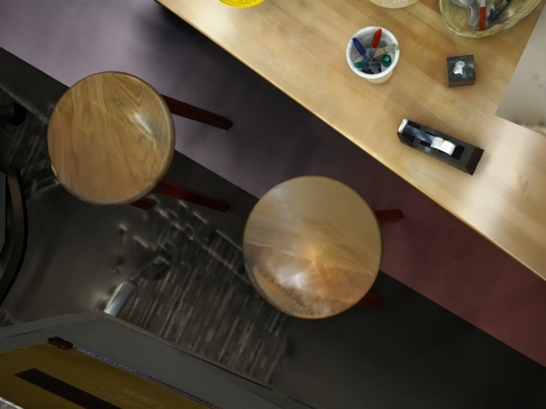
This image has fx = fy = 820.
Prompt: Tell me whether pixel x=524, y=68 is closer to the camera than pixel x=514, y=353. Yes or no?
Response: yes

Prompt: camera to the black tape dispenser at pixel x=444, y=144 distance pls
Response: approximately 1.46 m

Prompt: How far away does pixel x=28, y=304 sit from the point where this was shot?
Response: approximately 2.70 m

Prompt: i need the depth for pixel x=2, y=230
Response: approximately 2.62 m

